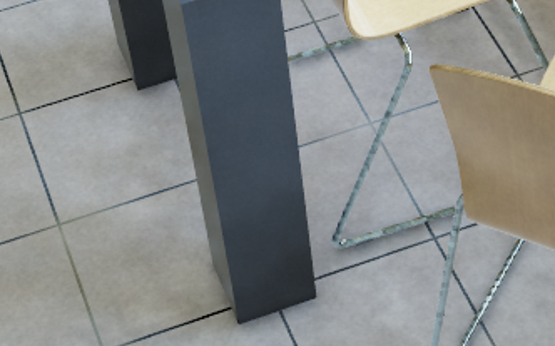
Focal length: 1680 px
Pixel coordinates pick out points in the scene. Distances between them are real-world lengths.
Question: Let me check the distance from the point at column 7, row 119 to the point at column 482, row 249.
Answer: About 0.9 meters.

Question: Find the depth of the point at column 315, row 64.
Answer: About 3.2 meters.

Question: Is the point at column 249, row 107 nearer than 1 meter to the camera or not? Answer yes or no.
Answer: No.

